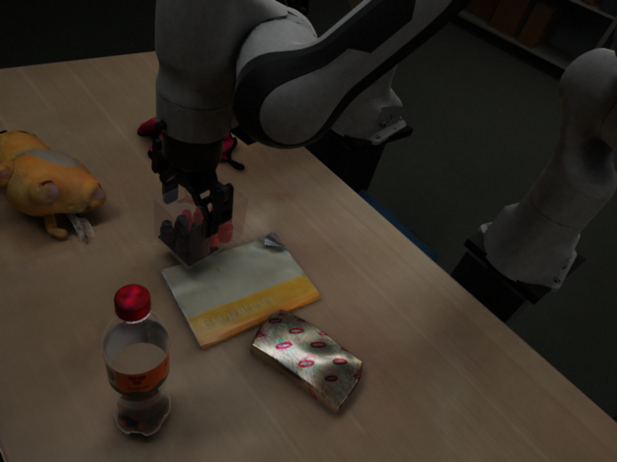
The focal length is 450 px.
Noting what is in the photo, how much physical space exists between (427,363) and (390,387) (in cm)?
8.1

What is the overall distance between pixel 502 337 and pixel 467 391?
13.9 centimetres

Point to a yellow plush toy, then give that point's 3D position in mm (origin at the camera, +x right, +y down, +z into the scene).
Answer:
[40,171], at (-392, -87, 664)

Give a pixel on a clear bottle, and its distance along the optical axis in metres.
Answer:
(131,349), 0.409 metres

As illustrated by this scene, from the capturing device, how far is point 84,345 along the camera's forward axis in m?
0.600

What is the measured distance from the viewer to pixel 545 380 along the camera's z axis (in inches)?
28.49

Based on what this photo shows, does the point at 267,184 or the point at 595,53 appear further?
the point at 267,184

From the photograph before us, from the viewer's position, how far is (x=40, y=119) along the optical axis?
905 mm

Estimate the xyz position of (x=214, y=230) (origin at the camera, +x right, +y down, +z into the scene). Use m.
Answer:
(-0.132, -0.001, 0.635)

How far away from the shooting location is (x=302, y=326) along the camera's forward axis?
2.159ft

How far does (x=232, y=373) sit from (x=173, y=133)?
0.326 meters

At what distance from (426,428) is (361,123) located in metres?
0.684

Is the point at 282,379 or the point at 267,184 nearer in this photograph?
the point at 282,379

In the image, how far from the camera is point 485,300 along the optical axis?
909 millimetres

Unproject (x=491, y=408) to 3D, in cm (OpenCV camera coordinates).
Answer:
(26.8, 26.1, 66.6)

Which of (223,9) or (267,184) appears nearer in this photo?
(223,9)

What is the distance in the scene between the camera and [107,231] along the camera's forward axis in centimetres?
74.3

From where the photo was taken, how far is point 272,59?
0.404 meters

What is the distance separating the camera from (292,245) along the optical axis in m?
0.812
